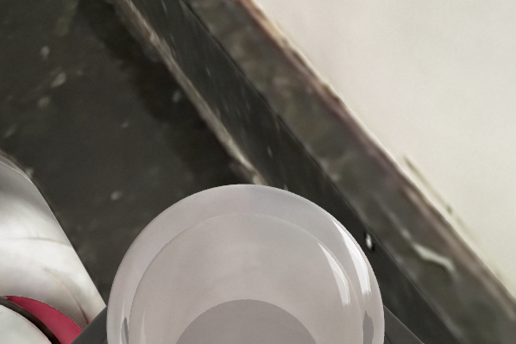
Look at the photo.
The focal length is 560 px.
Input: The red plate seen at 63,322 sits on which side of the fingers, left or right?
Output: left
